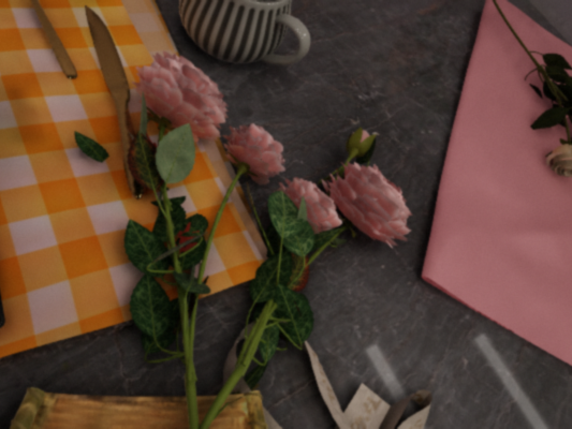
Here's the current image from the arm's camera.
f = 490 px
**Question:** What is the Euclidean distance between the fork at 66,67 and the gold knife at 118,88? Measure in centimeters.
**Answer:** About 4.5 centimetres.

**Question:** What is the Euclidean distance between the white ribbon at 372,407 and point 323,38? Measure in centimeters.
**Answer:** About 40.7 centimetres.

**Question:** What is the Euclidean distance between point 481,358 and point 410,240? Measure in centimeters.
**Answer:** About 11.2 centimetres.

**Question:** What is the Euclidean distance between point 480,83 and point 308,299? Measure in centimeters.
**Answer:** About 39.9 centimetres.

**Question:** What is the Euclidean distance between point 164,404 and point 287,147? Measure in centimeters.
**Answer:** About 25.3 centimetres.

